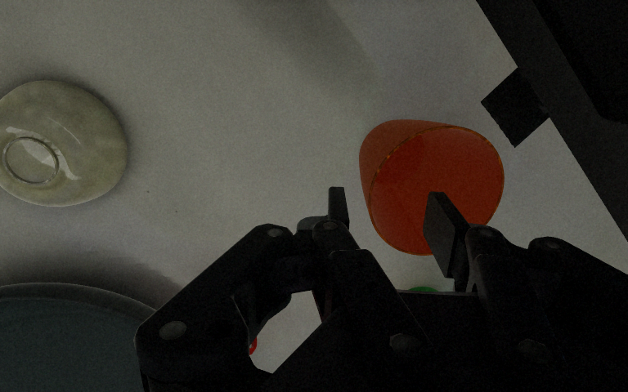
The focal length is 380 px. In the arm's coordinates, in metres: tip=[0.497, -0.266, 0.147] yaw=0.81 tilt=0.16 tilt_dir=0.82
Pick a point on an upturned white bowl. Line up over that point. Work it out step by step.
Upturned white bowl: pixel (79, 167)
Where the gripper would land: (338, 144)
Offset right in the picture ≈ -0.161 m
Offset up in the picture ≈ -0.003 m
Picture right, in the arm's axes = (cos(yaw), sin(yaw)) = (cos(0.81), sin(0.81)) = (0.689, 0.724)
Picture up, in the arm's axes = (-sin(yaw), cos(yaw)) = (-0.724, 0.689)
Move = offset right × picture right + offset up × picture up = -0.161 × (0.689, 0.724) + (-0.003) × (-0.724, 0.689) = (-0.109, -0.119) m
Goal = tip + move = (0.497, -0.266) + (-0.109, -0.119) = (0.388, -0.385) m
Length of the move = √((-0.109)² + (-0.119)²) = 0.161 m
Lined up already (within 0.02 m)? 0.161 ≥ 0.02, so no
